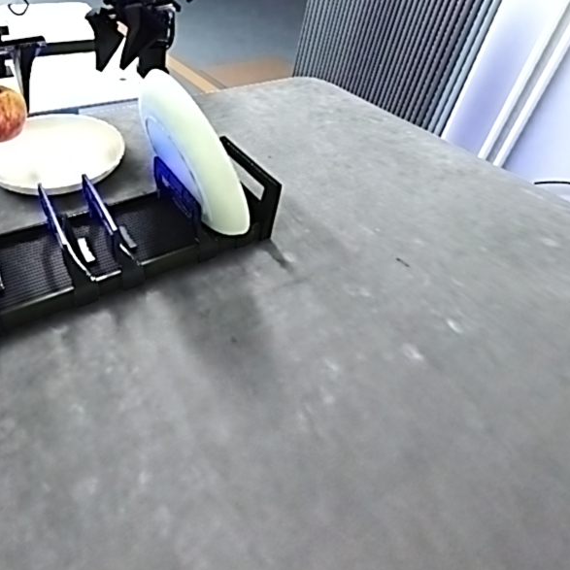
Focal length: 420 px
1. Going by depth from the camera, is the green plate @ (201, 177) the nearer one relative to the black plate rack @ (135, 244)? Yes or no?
yes
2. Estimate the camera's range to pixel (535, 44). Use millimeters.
Somewhere near 1176 millimeters.
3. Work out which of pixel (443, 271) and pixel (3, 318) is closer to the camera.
Should be pixel (3, 318).
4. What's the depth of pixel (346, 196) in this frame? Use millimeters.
Around 600 millimeters.
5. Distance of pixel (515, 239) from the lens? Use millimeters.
Looks like 612 millimeters.
